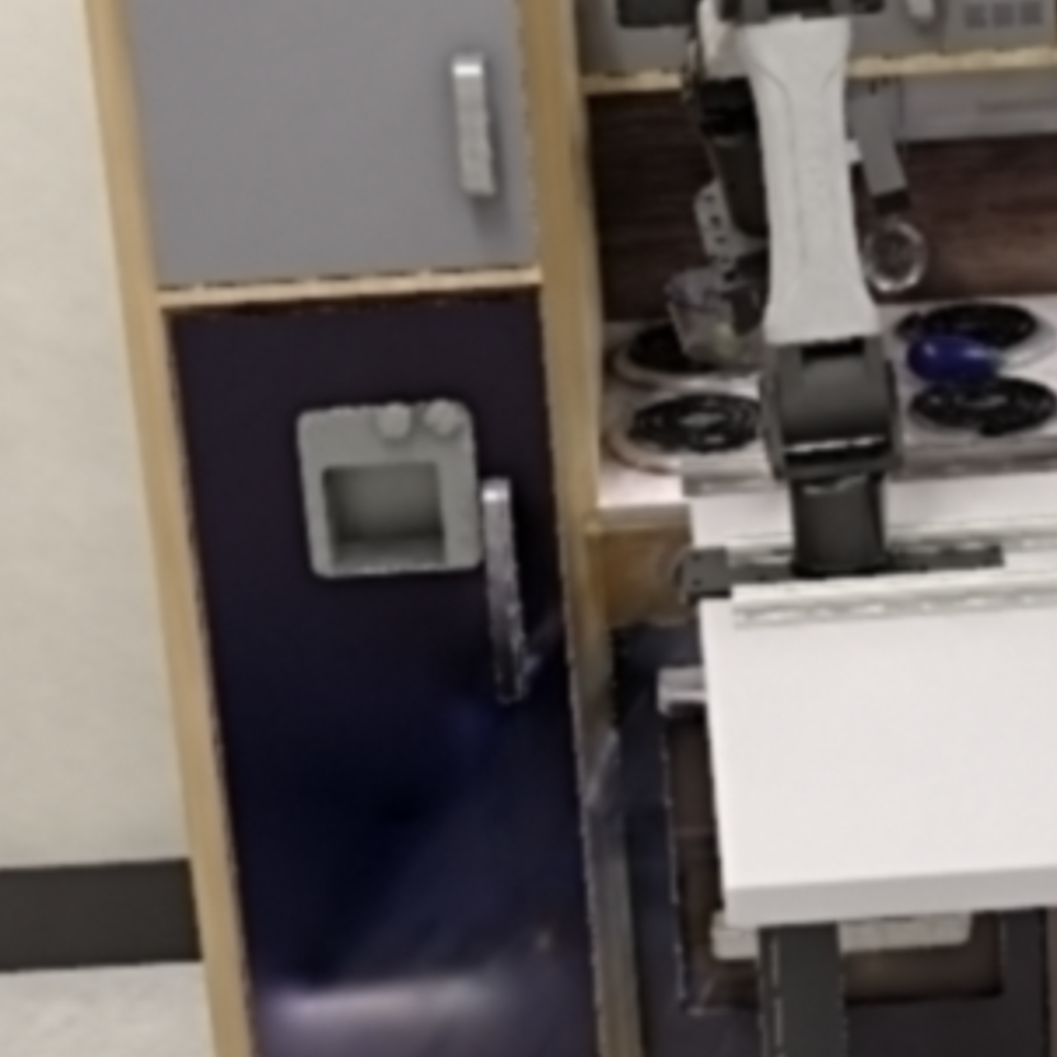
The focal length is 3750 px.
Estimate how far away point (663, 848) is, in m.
2.687
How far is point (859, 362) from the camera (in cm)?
229.2
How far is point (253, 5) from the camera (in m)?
2.459
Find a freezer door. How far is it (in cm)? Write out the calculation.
Position in the image: (295, 120)
Edge pixels: (137, 113), (524, 88)
Size in the image = √((524 - 137)² + (113 - 88)²) = 388 px
Real size ≈ 25.8 cm
Distance from the camera = focal length · real size / size in the image = 3750 · 25.8 / 388 = 249.4 cm
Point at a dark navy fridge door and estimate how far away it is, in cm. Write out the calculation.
Position in the image: (341, 519)
Edge pixels: (221, 728), (573, 700)
Size in the image = √((573 - 221)² + (728 - 700)²) = 353 px
Real size ≈ 25.0 cm
Distance from the camera = focal length · real size / size in the image = 3750 · 25.0 / 353 = 265.6 cm
